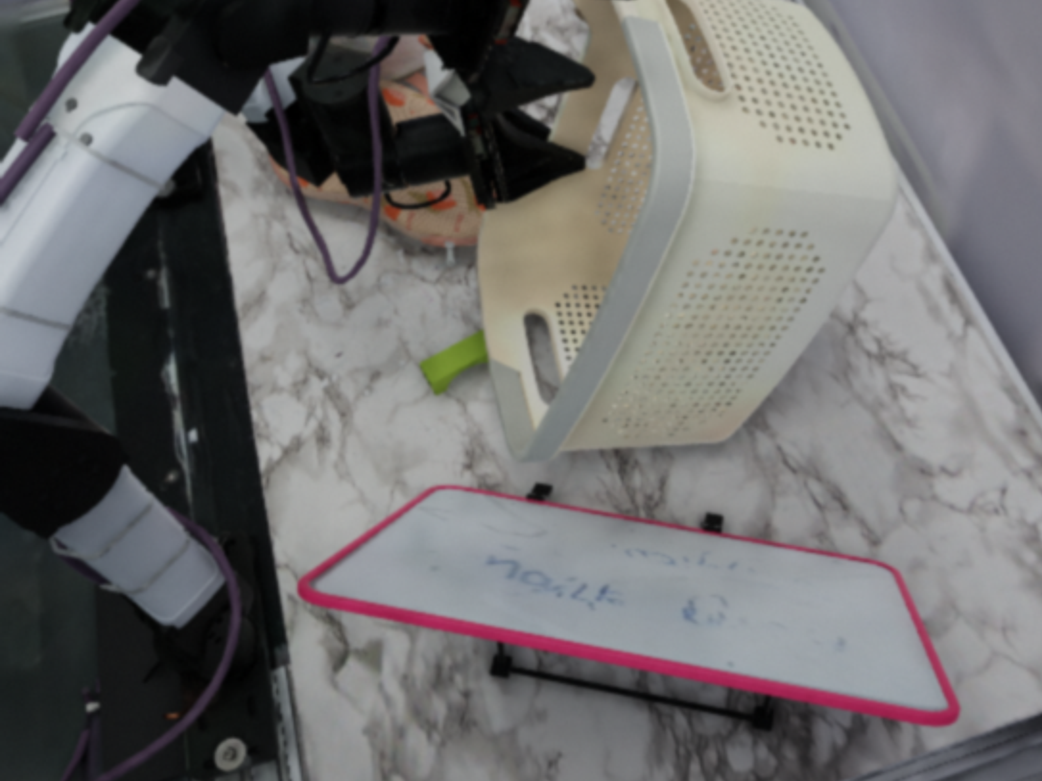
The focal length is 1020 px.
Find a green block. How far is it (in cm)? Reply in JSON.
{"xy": [465, 355], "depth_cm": 98.2}
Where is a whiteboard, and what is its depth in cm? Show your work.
Location: (856, 659)
Opposite edges: (349, 543), (942, 664)
Apparent size = √((942 - 349)² + (664 - 543)²) = 605 px
Actual size ≈ 40.9 cm
Depth = focal length · actual size / apparent size = 1020 · 40.9 / 605 = 69.0 cm
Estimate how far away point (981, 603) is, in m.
0.88
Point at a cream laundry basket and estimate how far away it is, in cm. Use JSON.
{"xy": [785, 181], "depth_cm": 66.0}
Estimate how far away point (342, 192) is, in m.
1.07
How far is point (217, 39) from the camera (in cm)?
47.1
